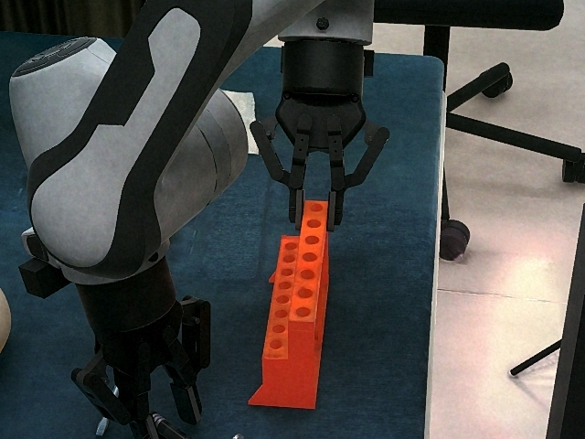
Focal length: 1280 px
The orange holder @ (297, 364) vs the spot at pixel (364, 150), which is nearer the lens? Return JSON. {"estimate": "orange holder @ (297, 364)"}
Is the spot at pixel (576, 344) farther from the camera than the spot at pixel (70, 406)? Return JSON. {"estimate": true}
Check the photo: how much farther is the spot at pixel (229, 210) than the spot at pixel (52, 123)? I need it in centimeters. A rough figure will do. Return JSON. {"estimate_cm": 44}
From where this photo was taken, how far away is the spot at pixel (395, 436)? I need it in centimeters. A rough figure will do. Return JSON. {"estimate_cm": 110}
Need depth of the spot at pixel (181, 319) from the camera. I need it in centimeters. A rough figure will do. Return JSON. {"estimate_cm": 106}
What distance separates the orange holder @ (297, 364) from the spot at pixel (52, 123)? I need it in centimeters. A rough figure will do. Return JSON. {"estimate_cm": 31}
